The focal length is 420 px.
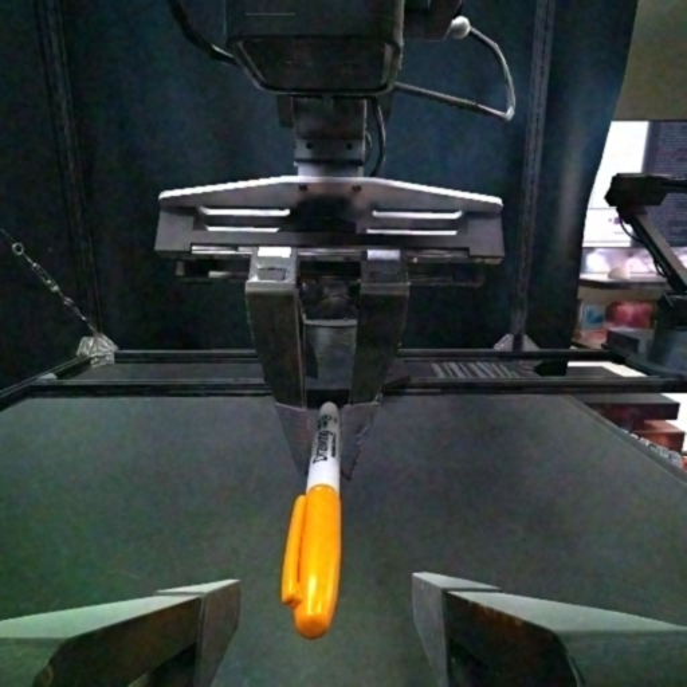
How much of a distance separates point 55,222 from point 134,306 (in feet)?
0.567

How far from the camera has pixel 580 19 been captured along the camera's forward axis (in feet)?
2.149

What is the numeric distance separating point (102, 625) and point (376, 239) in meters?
0.156

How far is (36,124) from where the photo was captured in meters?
0.623

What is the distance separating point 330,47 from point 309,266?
10.2cm

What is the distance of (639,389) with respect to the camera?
1.926 feet

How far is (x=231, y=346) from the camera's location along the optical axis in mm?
803

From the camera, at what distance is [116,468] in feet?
1.285

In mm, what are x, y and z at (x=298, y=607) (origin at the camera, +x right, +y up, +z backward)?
(-11, -63, -100)

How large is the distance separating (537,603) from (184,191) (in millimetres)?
183

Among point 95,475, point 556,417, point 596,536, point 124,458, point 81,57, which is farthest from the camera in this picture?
point 81,57

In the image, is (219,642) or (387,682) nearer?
(219,642)

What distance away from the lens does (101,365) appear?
0.727 meters

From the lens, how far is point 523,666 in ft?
0.206

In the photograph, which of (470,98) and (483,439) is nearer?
(483,439)

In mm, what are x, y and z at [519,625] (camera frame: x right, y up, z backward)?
(27, -43, -64)

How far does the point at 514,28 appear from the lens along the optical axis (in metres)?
0.652

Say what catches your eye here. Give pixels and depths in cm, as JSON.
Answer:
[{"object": "orange pen cap", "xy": [317, 608], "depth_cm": 9.9}, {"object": "marker pen", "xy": [326, 471], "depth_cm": 15.5}]
